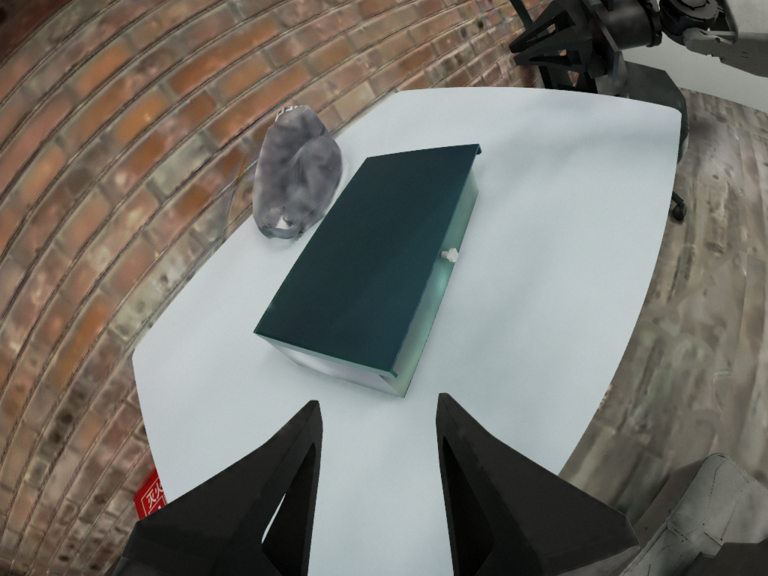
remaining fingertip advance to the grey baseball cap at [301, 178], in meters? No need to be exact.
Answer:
roughly 0.38 m
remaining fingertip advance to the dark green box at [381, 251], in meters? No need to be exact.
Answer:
roughly 0.17 m
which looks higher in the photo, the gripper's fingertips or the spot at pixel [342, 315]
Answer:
the spot at pixel [342, 315]
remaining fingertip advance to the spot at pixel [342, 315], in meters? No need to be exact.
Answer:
roughly 0.13 m
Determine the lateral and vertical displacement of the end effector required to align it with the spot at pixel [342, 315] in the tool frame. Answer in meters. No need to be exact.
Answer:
left: 0.03 m / down: 0.03 m
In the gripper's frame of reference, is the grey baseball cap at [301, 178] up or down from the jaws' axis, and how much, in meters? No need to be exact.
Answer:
up: 0.05 m
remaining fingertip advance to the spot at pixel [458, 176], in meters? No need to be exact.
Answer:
roughly 0.22 m
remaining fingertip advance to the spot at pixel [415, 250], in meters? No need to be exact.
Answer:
roughly 0.15 m
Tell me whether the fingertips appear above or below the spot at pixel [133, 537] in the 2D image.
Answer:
above
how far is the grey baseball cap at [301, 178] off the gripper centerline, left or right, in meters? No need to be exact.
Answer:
left: 0.11 m
